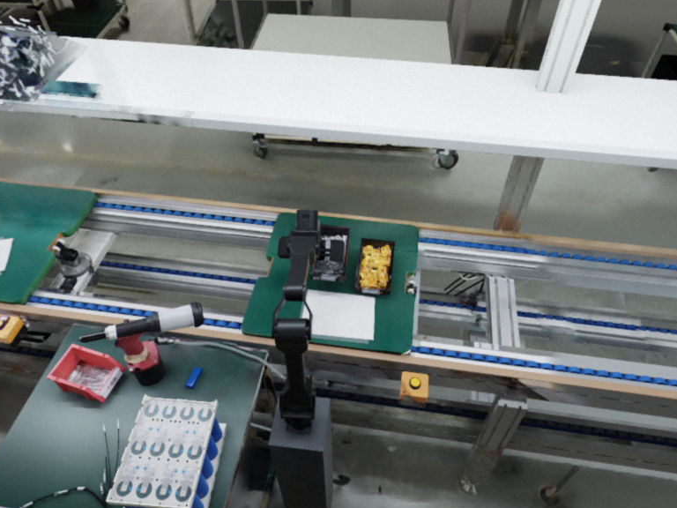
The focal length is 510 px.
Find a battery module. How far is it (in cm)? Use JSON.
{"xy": [161, 437], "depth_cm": 116.0}
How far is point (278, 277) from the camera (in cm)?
160.7
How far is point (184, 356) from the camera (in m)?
1.46
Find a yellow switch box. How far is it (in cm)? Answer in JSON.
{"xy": [11, 325], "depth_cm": 149.3}
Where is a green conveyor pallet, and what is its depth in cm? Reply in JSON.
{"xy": [43, 211], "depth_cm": 181.2}
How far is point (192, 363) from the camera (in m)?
1.45
